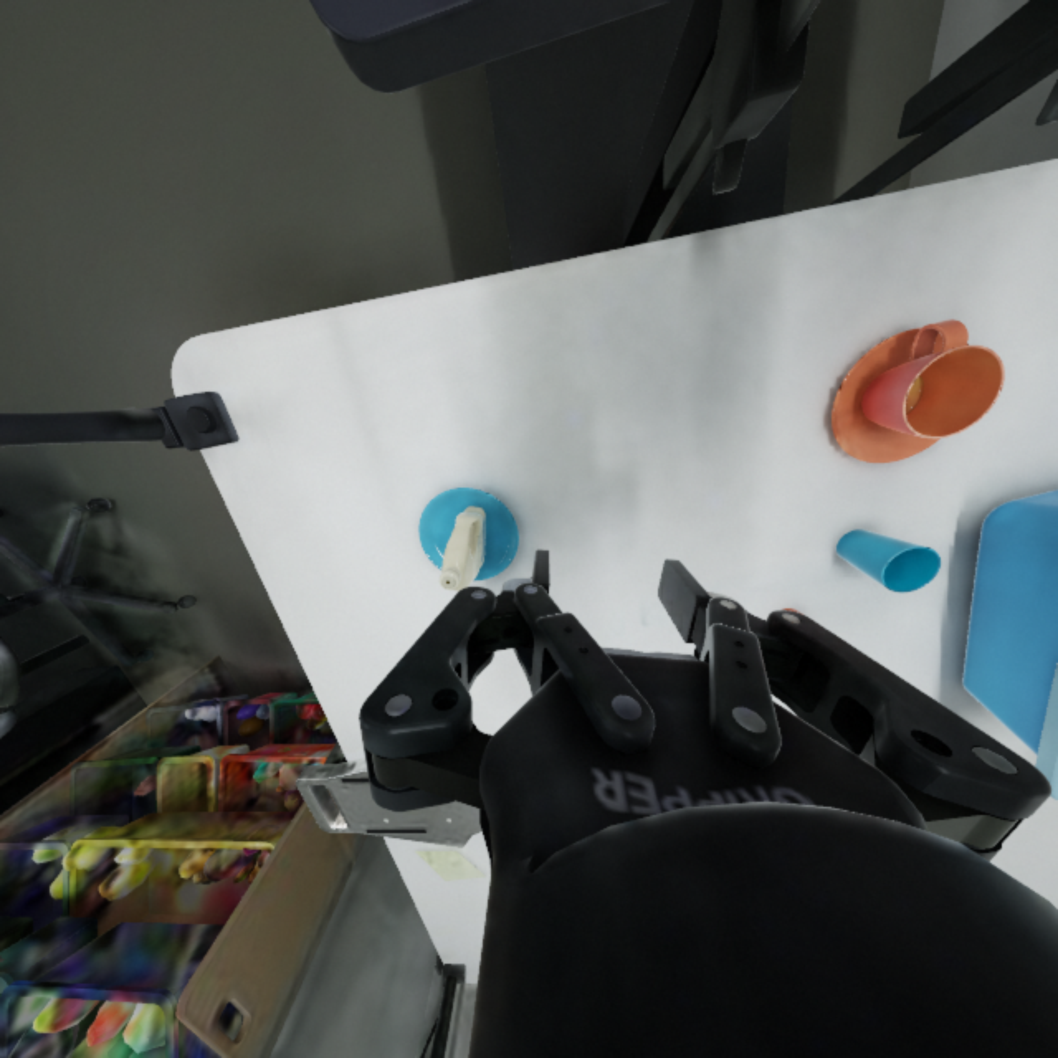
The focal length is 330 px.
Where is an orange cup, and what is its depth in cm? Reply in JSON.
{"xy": [900, 395], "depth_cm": 22.5}
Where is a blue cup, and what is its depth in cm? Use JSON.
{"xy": [918, 571], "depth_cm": 26.7}
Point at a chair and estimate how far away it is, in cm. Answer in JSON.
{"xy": [61, 577], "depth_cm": 116.9}
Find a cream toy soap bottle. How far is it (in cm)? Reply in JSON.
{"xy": [462, 541], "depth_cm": 25.6}
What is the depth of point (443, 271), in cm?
87.8
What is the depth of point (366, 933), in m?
0.87
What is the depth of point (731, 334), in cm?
25.6
